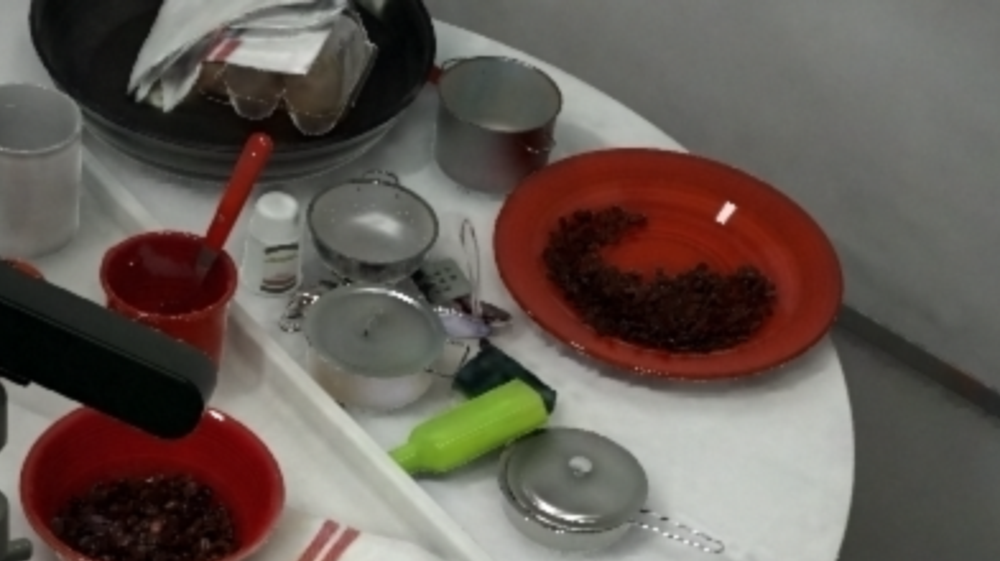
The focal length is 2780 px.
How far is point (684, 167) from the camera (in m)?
2.130
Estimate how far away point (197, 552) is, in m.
1.768
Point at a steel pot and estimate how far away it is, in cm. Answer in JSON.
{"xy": [506, 98], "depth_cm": 214.5}
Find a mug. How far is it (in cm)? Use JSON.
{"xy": [14, 118], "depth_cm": 198.0}
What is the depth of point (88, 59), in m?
2.154
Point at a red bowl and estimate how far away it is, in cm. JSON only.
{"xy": [253, 503], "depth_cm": 177.6}
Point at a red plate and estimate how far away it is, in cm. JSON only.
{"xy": [679, 205], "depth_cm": 211.8}
